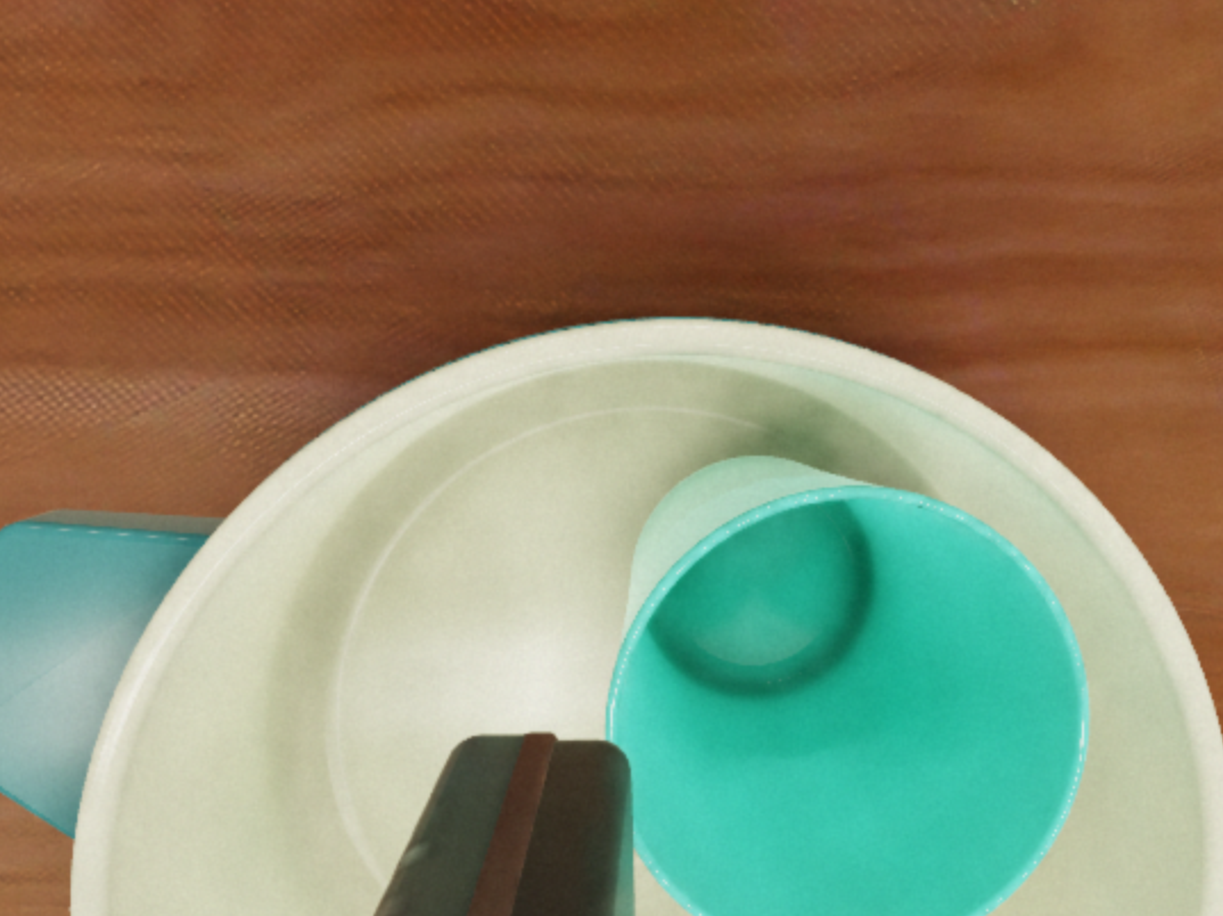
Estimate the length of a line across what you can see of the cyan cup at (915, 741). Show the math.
True size ≈ 5.0 cm
Edges: (615, 666), (1079, 782)
Apparent size = √((1079 − 615)² + (782 − 666)²) = 478 px
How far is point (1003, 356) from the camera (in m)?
0.167
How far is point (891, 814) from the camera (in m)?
0.121
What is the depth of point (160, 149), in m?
0.153
